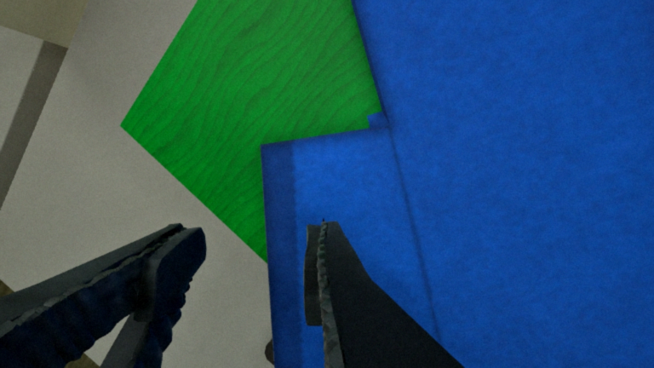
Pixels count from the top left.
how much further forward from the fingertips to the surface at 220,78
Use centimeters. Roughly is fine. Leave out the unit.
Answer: 6
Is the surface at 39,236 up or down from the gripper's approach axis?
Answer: down
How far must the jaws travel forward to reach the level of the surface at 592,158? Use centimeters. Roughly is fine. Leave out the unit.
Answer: 2
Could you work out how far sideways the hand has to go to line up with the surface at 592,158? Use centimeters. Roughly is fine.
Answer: right 11
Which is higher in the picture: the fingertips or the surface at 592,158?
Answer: the surface at 592,158
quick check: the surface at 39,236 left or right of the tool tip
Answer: left
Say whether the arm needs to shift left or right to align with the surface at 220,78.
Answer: left
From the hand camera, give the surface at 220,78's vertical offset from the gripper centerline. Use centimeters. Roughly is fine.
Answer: up 4
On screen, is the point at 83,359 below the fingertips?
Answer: yes
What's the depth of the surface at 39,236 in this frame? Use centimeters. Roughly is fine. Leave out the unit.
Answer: 28
